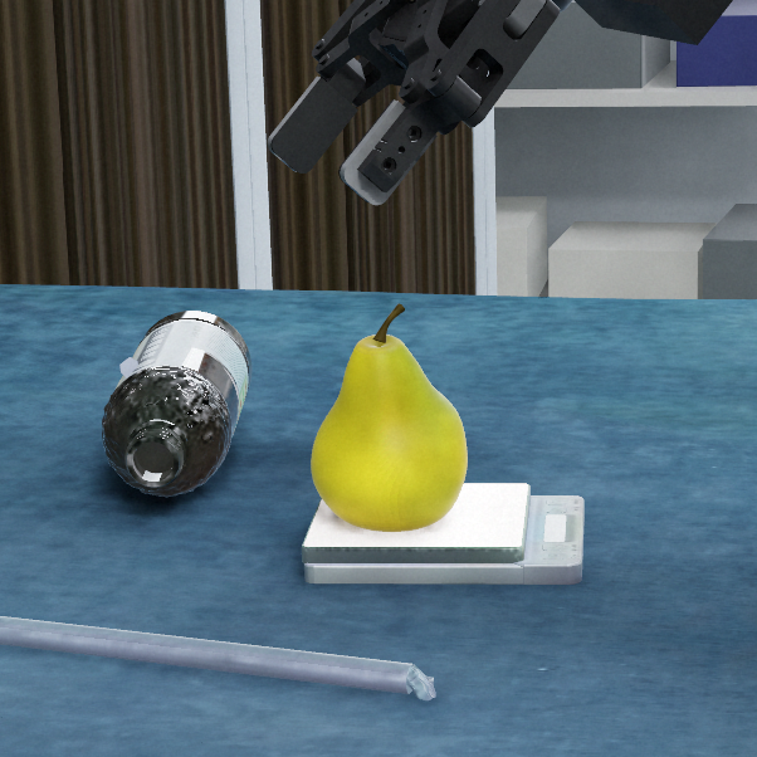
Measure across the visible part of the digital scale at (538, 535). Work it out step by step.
Actual span ≈ 12.7 cm
Opposite edges: (306, 534), (583, 534)
Span in the image = 583 - 306 = 277 px
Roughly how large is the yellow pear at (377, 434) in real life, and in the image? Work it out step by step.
Actual span ≈ 7.9 cm
Opposite edges: (345, 370), (425, 526)
Span in the image = √((425 - 345)² + (526 - 370)²) = 175 px
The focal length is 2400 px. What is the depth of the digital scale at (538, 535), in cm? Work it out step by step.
Depth = focal length · actual span / span in the image = 2400 · 12.7 / 277 = 110.0 cm
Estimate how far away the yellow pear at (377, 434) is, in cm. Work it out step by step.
Depth = focal length · actual span / span in the image = 2400 · 7.9 / 175 = 108.3 cm
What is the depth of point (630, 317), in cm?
157.7
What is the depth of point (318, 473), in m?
1.098
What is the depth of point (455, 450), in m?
1.087
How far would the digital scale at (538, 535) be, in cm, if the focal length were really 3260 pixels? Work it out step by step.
Depth = focal length · actual span / span in the image = 3260 · 12.7 / 277 = 149.5 cm
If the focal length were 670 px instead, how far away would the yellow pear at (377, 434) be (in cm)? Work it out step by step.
Depth = focal length · actual span / span in the image = 670 · 7.9 / 175 = 30.2 cm
